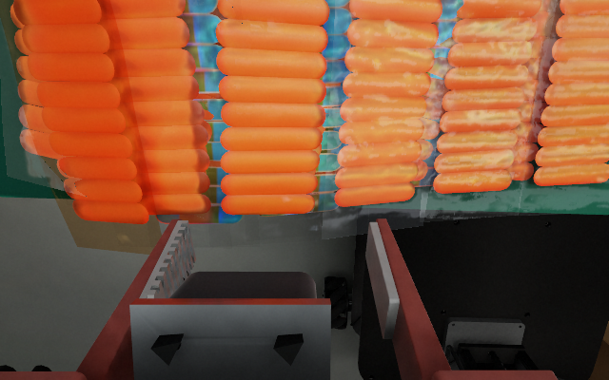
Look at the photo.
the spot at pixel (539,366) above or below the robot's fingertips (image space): below
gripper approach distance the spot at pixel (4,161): 156 mm
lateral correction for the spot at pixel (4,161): left
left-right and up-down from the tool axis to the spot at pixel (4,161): left by 239 mm and down by 43 mm
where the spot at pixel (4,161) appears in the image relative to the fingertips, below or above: above
